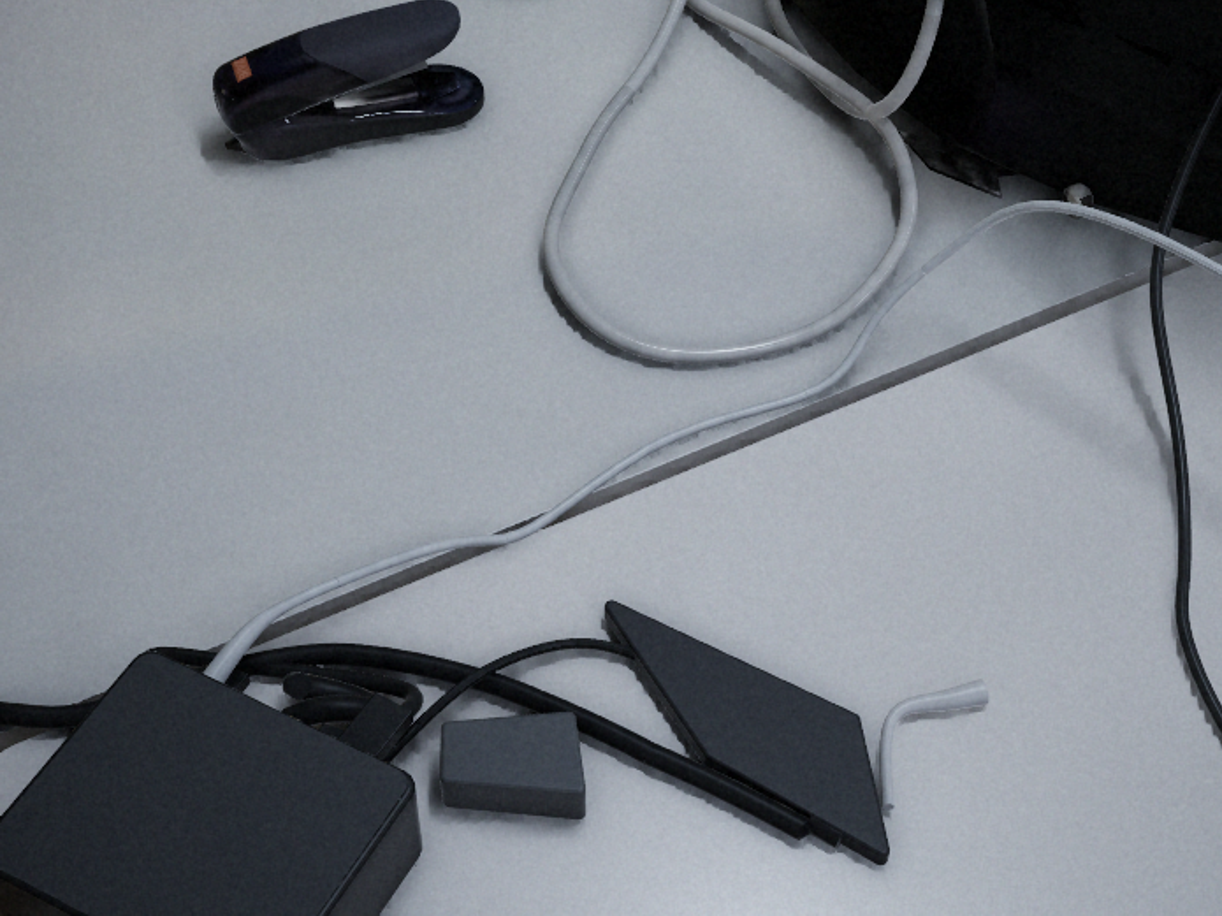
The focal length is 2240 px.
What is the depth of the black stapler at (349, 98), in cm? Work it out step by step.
Physical size ~ 6.2 cm
Edge pixels: (332, 21), (360, 142)
Size in pixels = sqrt((360 - 332)**2 + (142 - 21)**2) = 124 px
Distance = focal length * physical size / size in pixels = 2240 * 6.2 / 124 = 112.0 cm
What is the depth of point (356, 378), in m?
1.030
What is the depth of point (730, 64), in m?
1.176
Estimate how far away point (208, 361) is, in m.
1.035
